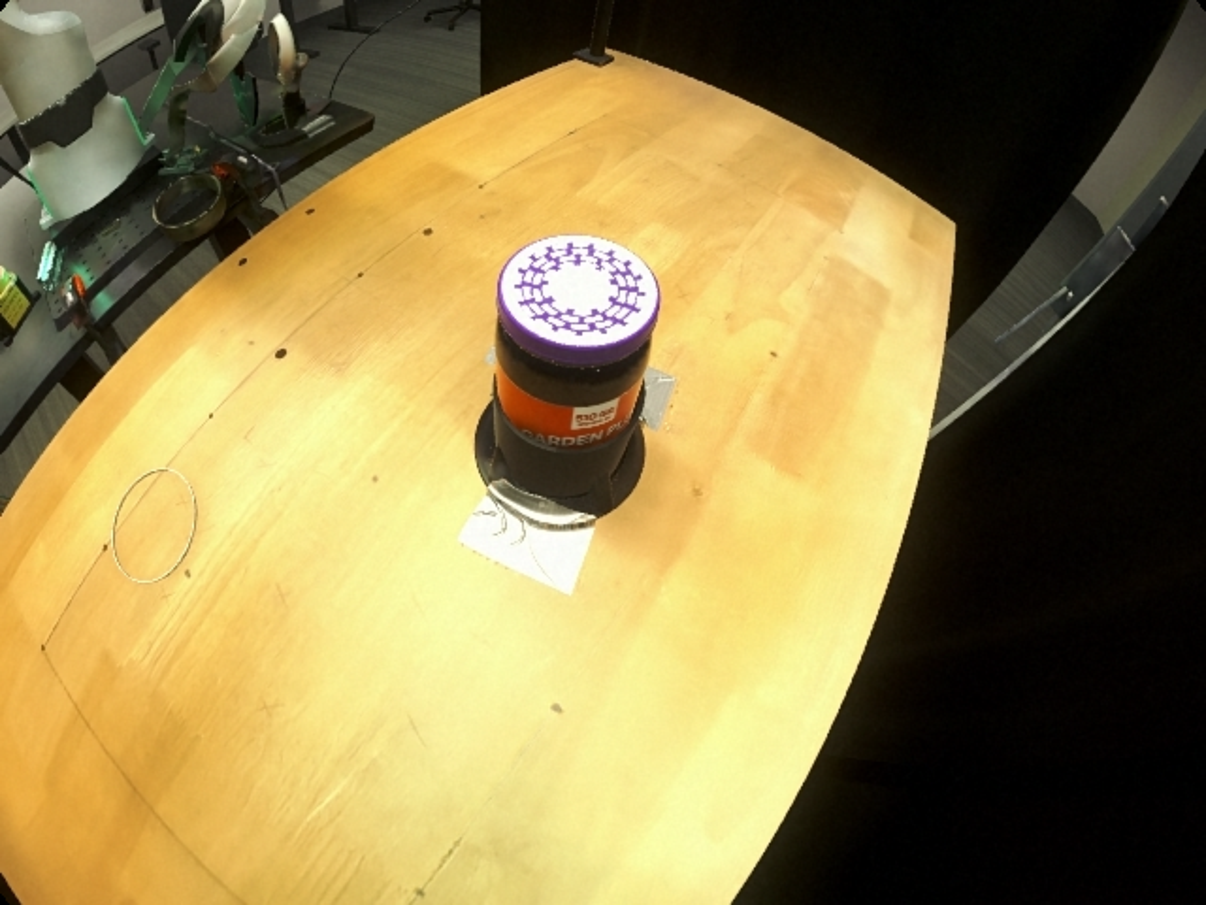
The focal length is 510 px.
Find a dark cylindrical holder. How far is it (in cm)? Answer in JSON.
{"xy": [566, 470], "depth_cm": 25.8}
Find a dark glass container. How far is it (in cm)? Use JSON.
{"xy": [551, 408], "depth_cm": 21.6}
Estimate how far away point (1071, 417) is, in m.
0.486
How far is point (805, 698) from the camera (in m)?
0.265
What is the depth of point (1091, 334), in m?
0.460
